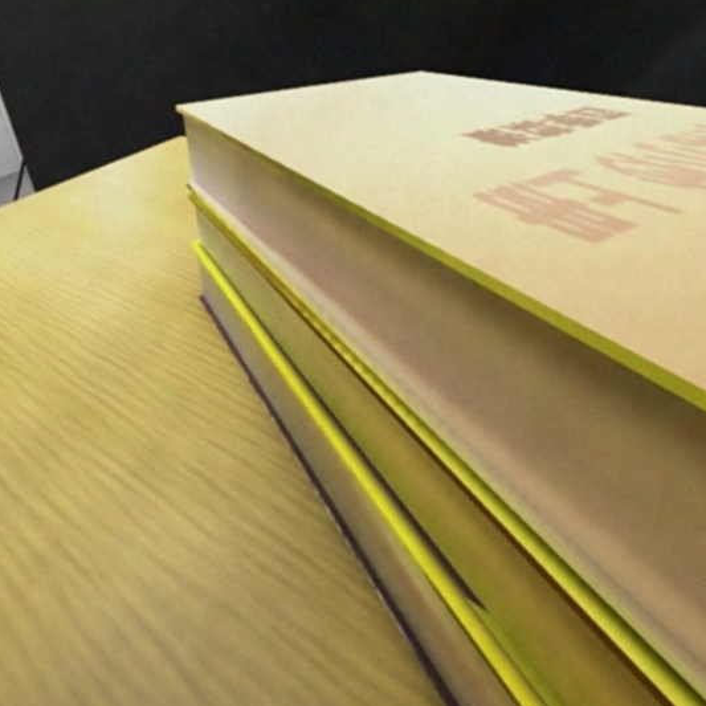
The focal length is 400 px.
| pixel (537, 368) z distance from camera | 8 cm |
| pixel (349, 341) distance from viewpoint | 12 cm |
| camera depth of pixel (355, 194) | 9 cm |
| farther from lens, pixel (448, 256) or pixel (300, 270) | pixel (300, 270) |
